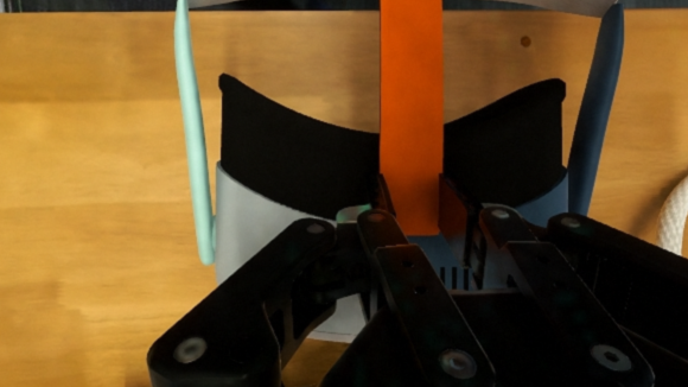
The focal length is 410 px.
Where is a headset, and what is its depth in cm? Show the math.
Pixel: (515, 150)
Edge pixels: (182, 116), (607, 124)
Size in pixels = √((607 - 182)² + (124 - 116)²) = 425 px
Real size ≈ 19.0 cm
Distance = focal length · real size / size in pixels = 410 · 19.0 / 425 = 18.3 cm
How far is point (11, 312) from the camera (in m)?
0.300
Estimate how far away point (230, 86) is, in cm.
18.2
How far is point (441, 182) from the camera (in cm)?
15.7
